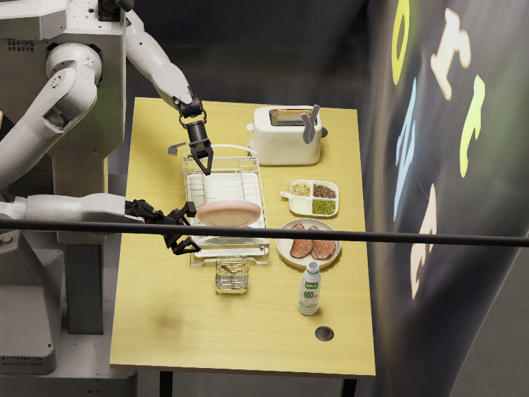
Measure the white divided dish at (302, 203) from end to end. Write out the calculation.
Real size ≈ 19.0 cm
Endpoints: (281, 196), (338, 199)
Apparent size = sqrt((338 - 281)^2 + (199 - 196)^2) = 57 px
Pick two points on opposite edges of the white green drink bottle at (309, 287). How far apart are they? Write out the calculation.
Real size ≈ 6.1 cm
Endpoints: (300, 286), (320, 289)
Apparent size = sqrt((320 - 300)^2 + (289 - 286)^2) = 20 px
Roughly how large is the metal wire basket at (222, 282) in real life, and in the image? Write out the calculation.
Real size ≈ 11.7 cm
Endpoints: (232, 255), (232, 292)
Apparent size = 292 - 255 = 37 px
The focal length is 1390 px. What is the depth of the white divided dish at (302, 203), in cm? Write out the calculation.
Depth = focal length * real size / apparent size = 1390 * 19.0 / 57 = 463.3 cm
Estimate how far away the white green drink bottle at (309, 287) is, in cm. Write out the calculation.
Depth = focal length * real size / apparent size = 1390 * 6.1 / 20 = 423.9 cm
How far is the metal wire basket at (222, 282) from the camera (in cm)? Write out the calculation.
Depth = focal length * real size / apparent size = 1390 * 11.7 / 37 = 439.5 cm
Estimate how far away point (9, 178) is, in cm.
385.5
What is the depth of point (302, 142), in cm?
470.9
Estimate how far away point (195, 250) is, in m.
4.067
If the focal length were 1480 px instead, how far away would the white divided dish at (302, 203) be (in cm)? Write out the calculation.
Depth = focal length * real size / apparent size = 1480 * 19.0 / 57 = 493.3 cm
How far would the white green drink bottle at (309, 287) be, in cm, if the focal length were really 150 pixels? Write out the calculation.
Depth = focal length * real size / apparent size = 150 * 6.1 / 20 = 45.8 cm
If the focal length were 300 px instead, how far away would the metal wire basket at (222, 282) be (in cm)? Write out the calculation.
Depth = focal length * real size / apparent size = 300 * 11.7 / 37 = 94.9 cm
